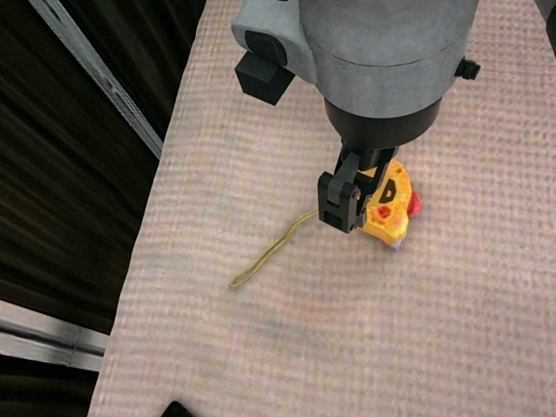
Checking pixel (343, 98) against pixel (466, 170), the one with less depth is pixel (343, 98).
The camera sees pixel (253, 371) at a depth of 45.1 cm.
The real-world distance between pixel (253, 371) and pixel (466, 170) is approximately 27.2 cm.
Along the camera's viewing axis, pixel (330, 27) is 23.7 cm out.
The depth of pixel (356, 359) is 44.3 cm.
From the viewpoint of this photo, pixel (360, 261) is 47.5 cm away.
The distance of pixel (343, 98) from pixel (312, 404) is about 27.3 cm.
